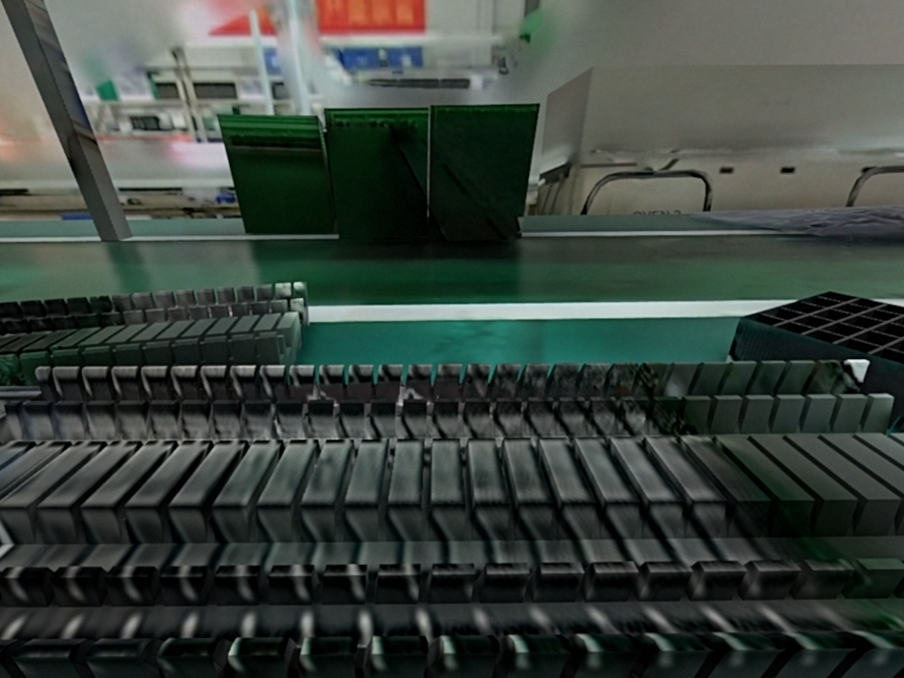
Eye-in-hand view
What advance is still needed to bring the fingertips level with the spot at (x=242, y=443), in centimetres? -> 7.4
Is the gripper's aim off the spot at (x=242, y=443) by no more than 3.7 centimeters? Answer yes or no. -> no
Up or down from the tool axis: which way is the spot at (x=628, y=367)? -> up
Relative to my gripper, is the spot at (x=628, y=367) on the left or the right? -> right
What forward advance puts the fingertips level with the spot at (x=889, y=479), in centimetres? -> 5.3
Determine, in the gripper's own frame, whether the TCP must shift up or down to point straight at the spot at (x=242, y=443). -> up
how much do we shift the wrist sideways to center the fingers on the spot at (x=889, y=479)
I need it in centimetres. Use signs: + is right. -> 15.9
